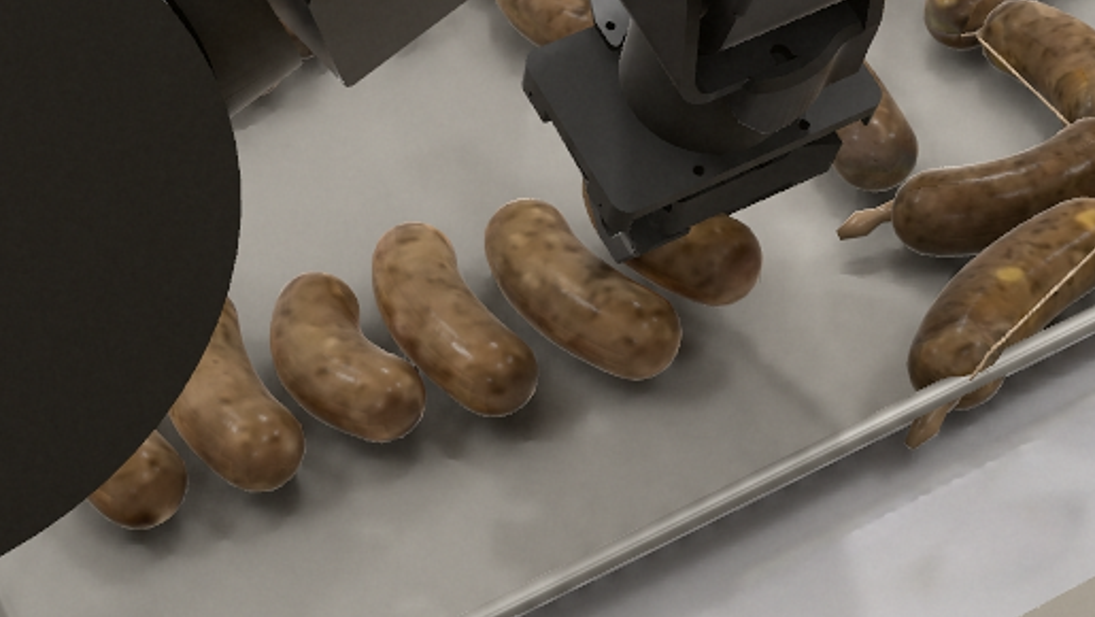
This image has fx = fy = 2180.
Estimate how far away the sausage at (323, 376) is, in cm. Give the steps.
Actual size ≈ 3.3 cm
Endpoints: (295, 399), (369, 340)
Apparent size = sqrt((369 - 295)^2 + (399 - 340)^2) = 95 px
Depth = focal length * actual size / apparent size = 2180 * 3.3 / 95 = 75.7 cm
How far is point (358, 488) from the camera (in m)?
0.737
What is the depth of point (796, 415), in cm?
74.1
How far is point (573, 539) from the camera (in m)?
0.707
